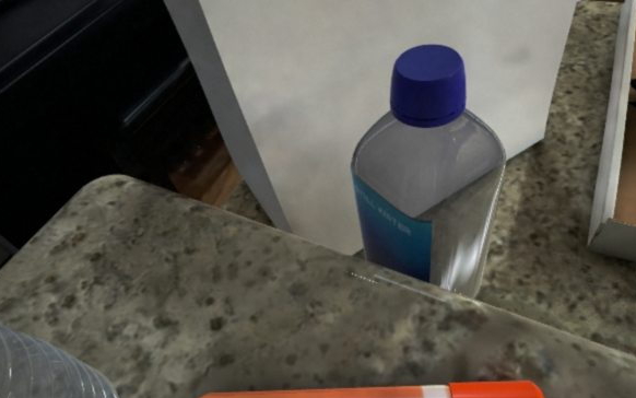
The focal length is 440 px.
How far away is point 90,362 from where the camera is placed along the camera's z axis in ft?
0.628

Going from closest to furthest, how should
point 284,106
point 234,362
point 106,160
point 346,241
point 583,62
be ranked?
point 234,362 → point 284,106 → point 346,241 → point 583,62 → point 106,160

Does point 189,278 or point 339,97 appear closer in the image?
point 189,278

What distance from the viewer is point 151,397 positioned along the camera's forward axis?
177 millimetres

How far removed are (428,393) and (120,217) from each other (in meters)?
0.184

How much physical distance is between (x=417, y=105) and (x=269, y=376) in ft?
0.402

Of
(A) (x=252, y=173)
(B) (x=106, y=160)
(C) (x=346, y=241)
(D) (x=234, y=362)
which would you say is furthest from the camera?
(B) (x=106, y=160)

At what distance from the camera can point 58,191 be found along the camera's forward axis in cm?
144.6

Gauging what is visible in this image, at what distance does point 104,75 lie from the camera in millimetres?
1258

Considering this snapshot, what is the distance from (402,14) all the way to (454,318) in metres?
0.154

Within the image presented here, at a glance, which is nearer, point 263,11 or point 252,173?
point 263,11

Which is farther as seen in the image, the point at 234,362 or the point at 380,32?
the point at 380,32

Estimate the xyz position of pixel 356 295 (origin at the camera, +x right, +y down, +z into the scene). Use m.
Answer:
(0.017, 0.042, 0.192)

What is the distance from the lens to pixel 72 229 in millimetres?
244

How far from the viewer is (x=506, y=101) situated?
32.7 centimetres

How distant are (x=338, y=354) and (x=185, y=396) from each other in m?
0.063

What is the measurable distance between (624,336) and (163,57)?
4.193ft

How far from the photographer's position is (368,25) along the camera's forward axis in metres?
0.226

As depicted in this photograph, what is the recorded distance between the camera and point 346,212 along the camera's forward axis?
30.9 centimetres

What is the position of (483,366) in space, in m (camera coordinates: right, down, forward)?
(0.061, 0.062, 0.166)

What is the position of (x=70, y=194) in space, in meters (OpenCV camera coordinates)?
(-0.841, -0.017, 1.487)

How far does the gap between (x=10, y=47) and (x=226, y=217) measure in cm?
96.3

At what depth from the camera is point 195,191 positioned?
162.1cm
